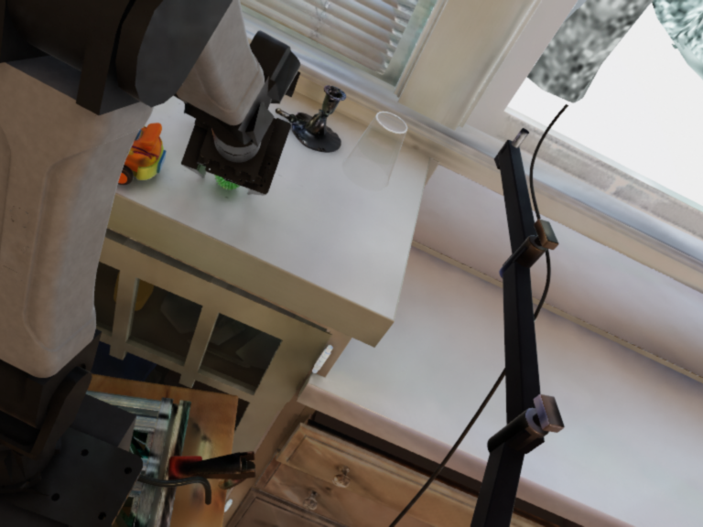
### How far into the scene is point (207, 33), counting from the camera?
Approx. 280 mm

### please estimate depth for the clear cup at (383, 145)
Approx. 831 mm

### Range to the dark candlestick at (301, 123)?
Approx. 912 mm

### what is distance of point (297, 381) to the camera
Approx. 886 mm

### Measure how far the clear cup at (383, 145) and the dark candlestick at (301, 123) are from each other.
Approx. 169 mm

